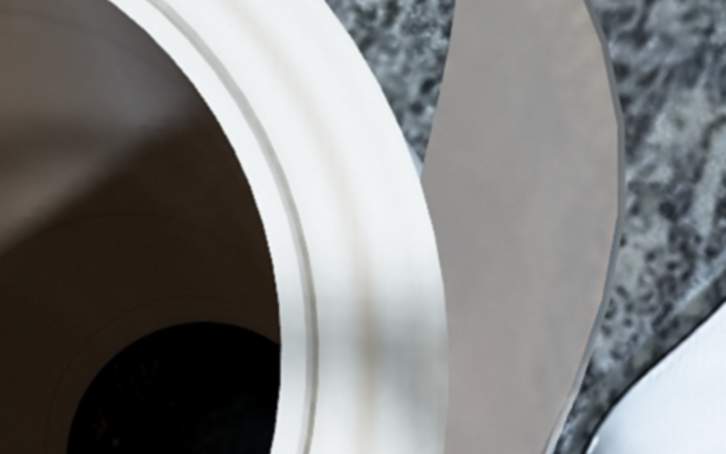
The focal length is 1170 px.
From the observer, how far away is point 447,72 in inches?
5.51

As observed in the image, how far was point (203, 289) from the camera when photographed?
285mm

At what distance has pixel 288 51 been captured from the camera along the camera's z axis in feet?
0.325

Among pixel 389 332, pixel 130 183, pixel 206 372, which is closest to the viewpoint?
pixel 389 332

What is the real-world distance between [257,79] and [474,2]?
33 millimetres

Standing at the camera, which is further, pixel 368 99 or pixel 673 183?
pixel 673 183

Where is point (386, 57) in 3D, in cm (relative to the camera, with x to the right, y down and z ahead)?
(0.7, -5.2, 36.3)

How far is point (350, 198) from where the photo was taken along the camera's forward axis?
96 millimetres

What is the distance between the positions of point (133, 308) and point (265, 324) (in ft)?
0.113

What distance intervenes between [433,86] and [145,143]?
0.701ft

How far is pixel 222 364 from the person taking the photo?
0.342 meters

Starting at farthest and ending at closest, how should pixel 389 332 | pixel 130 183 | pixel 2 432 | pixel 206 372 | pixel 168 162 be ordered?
pixel 206 372 > pixel 2 432 > pixel 130 183 > pixel 168 162 > pixel 389 332

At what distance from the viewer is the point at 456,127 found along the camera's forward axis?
0.479ft

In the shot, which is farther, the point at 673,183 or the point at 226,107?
the point at 673,183

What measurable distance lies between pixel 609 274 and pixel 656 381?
0.253 meters

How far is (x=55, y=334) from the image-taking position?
0.923 ft

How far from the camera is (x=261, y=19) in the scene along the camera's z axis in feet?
0.327

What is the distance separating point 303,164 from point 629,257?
0.265m

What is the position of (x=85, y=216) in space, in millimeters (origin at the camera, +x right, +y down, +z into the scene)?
(-50, -2, 211)

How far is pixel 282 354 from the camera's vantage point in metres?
0.094

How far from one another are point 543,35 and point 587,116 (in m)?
0.010

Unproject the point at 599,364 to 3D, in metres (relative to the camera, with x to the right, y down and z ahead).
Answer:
(0.069, 0.040, 0.341)

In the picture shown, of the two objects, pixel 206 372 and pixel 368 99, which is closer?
pixel 368 99
